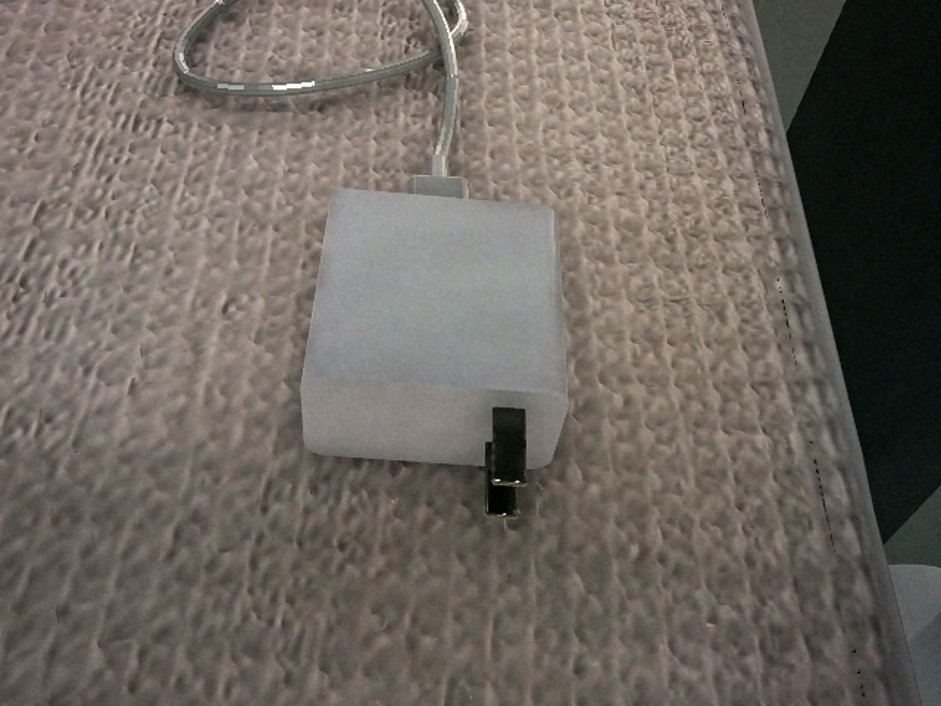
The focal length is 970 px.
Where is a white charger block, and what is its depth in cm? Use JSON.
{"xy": [444, 380], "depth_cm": 17.5}
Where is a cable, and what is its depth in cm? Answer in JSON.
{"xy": [456, 36], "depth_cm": 27.7}
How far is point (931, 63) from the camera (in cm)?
42.2
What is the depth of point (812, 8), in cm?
173.1
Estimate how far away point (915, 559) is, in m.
1.055
